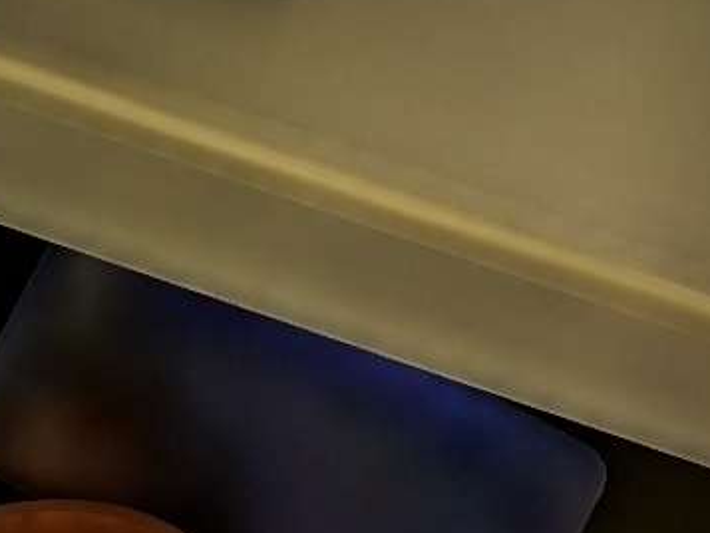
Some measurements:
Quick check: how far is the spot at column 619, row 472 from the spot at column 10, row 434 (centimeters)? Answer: My estimate is 11.2cm.
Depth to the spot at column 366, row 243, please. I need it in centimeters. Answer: About 10.0cm from the camera.
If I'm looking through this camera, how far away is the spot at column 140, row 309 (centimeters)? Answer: The depth is 18.2cm.
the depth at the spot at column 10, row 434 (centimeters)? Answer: The spot at column 10, row 434 sits about 18.0cm away.
